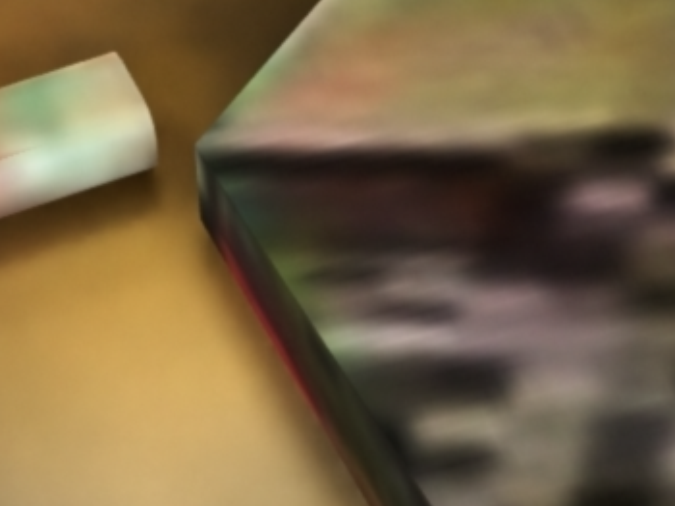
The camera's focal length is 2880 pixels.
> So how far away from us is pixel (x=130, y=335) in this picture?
roughly 0.554 m
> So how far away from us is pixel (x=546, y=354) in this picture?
roughly 0.511 m
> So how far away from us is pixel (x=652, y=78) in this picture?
roughly 0.567 m
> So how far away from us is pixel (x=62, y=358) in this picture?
roughly 0.550 m
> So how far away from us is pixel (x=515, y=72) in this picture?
roughly 0.571 m
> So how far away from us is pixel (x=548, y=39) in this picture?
roughly 0.579 m
